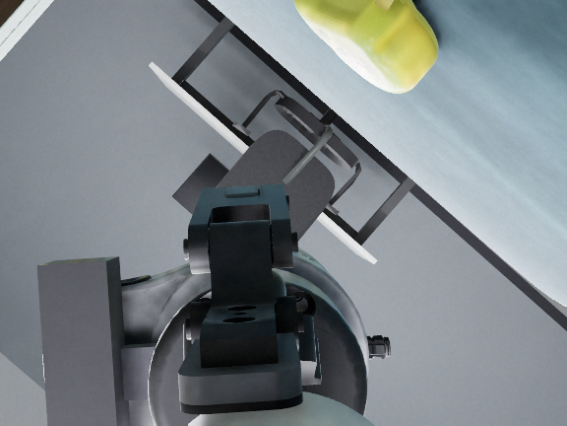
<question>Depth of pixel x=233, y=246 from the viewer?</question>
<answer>17.7 cm</answer>
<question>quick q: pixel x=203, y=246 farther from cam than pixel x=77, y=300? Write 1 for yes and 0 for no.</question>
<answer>0</answer>
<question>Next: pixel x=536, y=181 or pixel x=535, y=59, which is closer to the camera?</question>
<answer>pixel x=535, y=59</answer>
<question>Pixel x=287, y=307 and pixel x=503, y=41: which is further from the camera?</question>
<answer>pixel x=503, y=41</answer>
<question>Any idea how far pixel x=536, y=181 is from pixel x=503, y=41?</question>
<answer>17.1 cm</answer>
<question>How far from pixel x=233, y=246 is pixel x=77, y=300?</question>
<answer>12.1 cm</answer>
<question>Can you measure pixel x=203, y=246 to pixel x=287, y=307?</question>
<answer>2.4 cm</answer>
